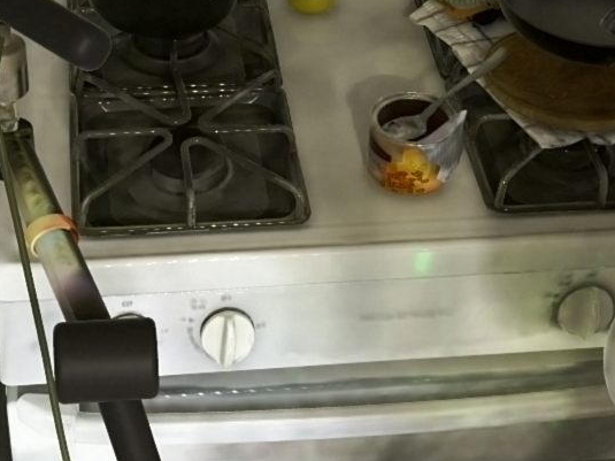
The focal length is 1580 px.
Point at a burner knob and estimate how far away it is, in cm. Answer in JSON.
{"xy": [575, 305], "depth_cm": 148.0}
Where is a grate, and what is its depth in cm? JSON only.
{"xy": [143, 159], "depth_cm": 148.3}
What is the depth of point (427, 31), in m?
1.731
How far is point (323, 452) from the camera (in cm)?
155.6
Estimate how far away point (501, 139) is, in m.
1.621
